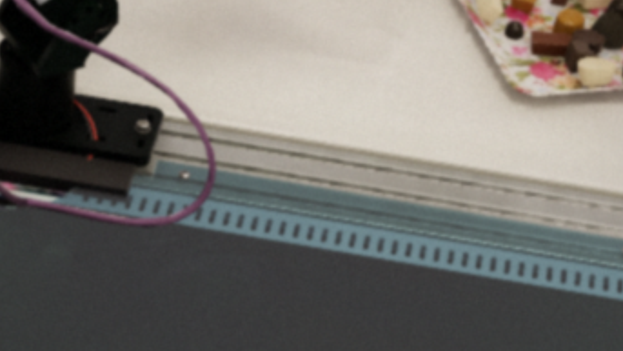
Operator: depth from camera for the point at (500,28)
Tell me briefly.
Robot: About 2.27 m from the camera.
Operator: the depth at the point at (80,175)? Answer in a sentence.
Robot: Its depth is about 2.03 m.
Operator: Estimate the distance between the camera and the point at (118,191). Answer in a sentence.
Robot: Its depth is about 2.02 m.
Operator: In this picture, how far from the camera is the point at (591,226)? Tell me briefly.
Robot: 2.07 m or so.
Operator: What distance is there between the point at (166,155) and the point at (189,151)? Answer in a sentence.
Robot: It comes to 0.02 m.
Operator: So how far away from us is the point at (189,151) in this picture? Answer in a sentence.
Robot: I'd estimate 2.09 m.
